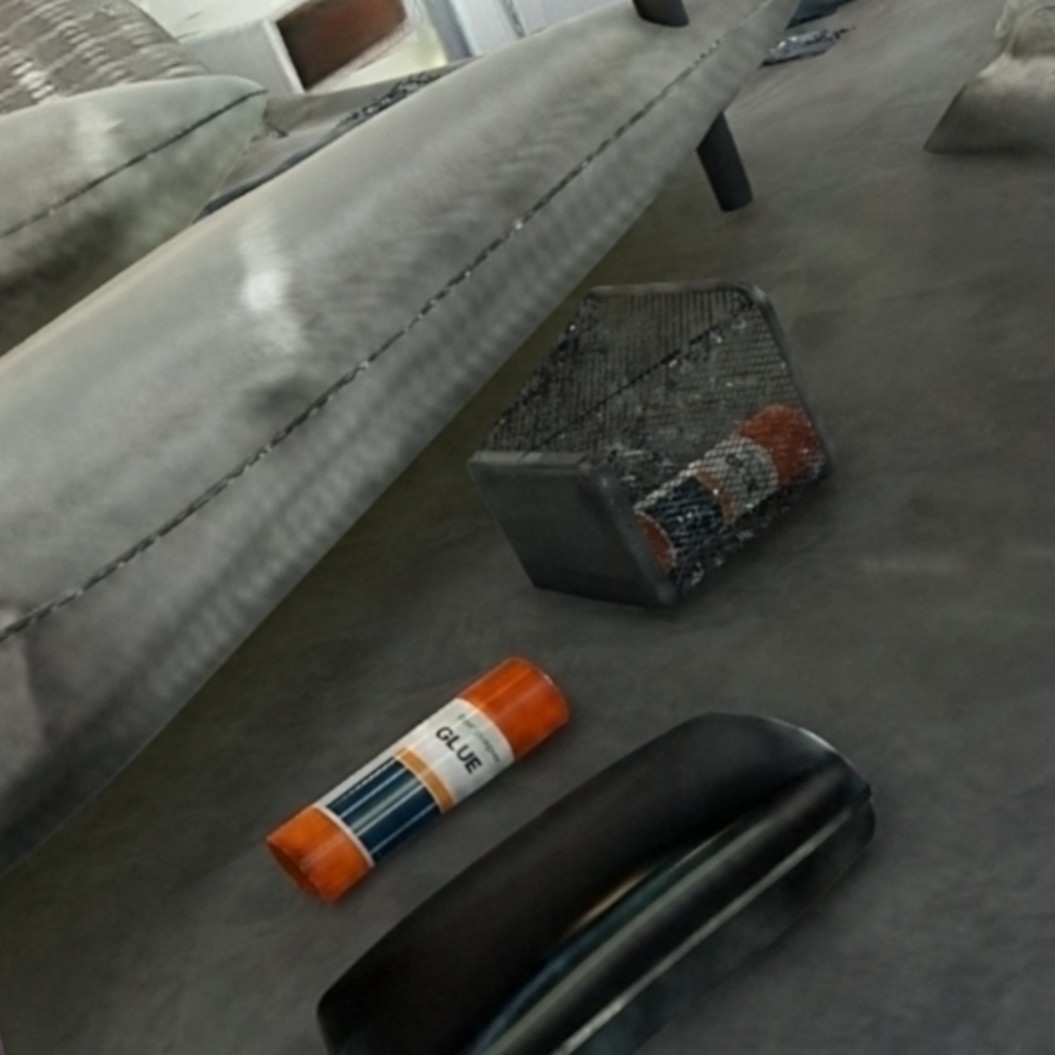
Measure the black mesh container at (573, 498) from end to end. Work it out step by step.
True size ≈ 13.3 cm
Edge pixels: (510, 546), (780, 325)
Size in the image = √((780 − 510)² + (546 − 325)²) = 349 px
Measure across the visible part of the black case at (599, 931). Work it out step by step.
True size ≈ 6.7 cm
Edge pixels: (515, 829), (672, 1018)
Size in the image = √((672 − 515)² + (1018 − 829)²) = 246 px
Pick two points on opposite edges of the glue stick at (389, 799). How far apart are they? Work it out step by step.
True size ≈ 8.4 cm
Edge pixels: (290, 877), (490, 721)
Size in the image = √((490 − 290)² + (877 − 721)²) = 254 px
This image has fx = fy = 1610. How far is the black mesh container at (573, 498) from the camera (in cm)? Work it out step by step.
Distance from the camera = focal length × true size / size in the image = 1610 × 13.3 / 349 = 61.4 cm
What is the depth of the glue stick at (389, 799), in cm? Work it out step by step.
Distance from the camera = focal length × true size / size in the image = 1610 × 8.4 / 254 = 53.2 cm
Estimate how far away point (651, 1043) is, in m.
0.403
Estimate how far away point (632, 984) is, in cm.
40.3
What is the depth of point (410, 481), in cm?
80.3
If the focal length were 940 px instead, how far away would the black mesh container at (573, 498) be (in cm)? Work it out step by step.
Distance from the camera = focal length × true size / size in the image = 940 × 13.3 / 349 = 35.8 cm
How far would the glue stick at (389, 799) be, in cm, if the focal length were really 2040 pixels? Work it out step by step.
Distance from the camera = focal length × true size / size in the image = 2040 × 8.4 / 254 = 67.5 cm
